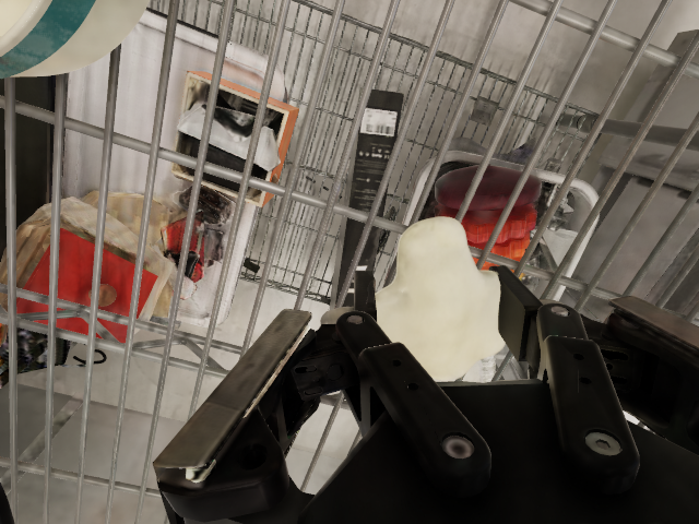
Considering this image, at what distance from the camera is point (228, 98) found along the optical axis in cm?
53.1

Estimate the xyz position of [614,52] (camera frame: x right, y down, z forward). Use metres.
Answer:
(0.538, -0.425, 0.807)

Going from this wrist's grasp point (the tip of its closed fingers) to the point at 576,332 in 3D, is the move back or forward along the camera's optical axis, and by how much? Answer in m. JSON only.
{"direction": "back", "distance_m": 0.061}

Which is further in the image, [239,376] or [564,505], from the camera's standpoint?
[239,376]

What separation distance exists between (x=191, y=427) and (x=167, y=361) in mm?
155

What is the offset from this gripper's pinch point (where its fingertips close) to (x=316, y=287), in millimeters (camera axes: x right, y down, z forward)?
(-119, 55, 847)

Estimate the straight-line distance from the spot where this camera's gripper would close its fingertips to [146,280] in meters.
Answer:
0.389

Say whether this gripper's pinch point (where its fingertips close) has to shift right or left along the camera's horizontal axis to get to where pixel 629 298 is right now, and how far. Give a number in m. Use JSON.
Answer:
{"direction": "right", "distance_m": 0.050}

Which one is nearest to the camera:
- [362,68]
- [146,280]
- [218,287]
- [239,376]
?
[239,376]

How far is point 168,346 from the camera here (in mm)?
212

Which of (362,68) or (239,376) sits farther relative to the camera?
(362,68)

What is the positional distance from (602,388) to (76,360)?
1329mm

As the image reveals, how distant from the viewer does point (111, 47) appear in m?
0.146

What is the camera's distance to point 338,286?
2.374 feet

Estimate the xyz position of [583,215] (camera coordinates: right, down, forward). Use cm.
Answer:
(39.7, -7.9, 67.3)

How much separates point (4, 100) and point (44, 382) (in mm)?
1284

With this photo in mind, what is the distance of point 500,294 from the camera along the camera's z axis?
15.2cm

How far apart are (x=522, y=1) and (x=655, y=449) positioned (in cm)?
15.8

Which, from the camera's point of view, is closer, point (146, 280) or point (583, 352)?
point (583, 352)

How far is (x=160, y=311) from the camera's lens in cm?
56.4

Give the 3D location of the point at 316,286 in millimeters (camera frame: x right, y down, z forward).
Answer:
(-85, 63, 1017)

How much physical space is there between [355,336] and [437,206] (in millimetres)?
547

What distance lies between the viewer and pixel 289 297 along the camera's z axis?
1029 millimetres

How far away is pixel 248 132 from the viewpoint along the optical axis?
1.660 feet

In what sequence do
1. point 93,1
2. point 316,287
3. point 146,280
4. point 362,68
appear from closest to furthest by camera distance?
point 93,1 < point 146,280 < point 362,68 < point 316,287

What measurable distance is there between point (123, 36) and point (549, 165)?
25.73 inches

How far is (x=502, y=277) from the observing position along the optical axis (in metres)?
0.151
